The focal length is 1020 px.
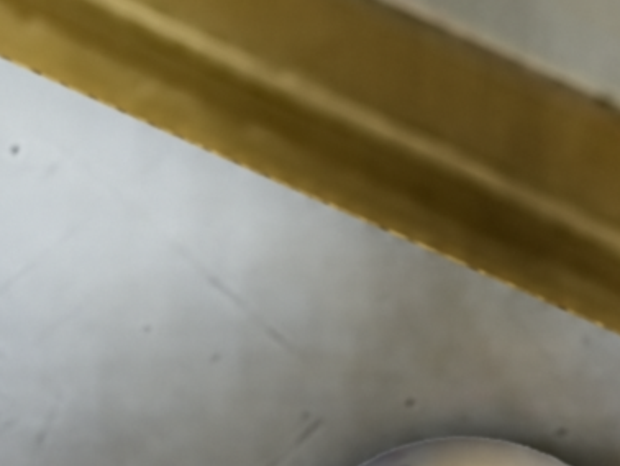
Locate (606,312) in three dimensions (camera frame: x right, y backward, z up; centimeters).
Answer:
(1.8, -6.0, -0.5)

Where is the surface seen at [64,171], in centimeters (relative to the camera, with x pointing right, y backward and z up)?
(-2.8, -12.3, 0.7)

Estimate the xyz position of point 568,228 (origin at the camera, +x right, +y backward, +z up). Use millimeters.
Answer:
(15, -59, 0)

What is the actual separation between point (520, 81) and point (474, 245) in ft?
0.033

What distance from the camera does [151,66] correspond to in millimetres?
62

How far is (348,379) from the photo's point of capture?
122mm

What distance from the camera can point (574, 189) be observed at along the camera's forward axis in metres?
0.059

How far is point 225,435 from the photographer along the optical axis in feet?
0.410

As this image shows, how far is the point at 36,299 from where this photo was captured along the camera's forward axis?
4.95 inches

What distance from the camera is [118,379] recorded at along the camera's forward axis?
0.126m

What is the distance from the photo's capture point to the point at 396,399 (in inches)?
4.78

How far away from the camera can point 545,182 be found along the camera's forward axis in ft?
0.194

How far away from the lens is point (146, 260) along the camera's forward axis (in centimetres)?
12.3
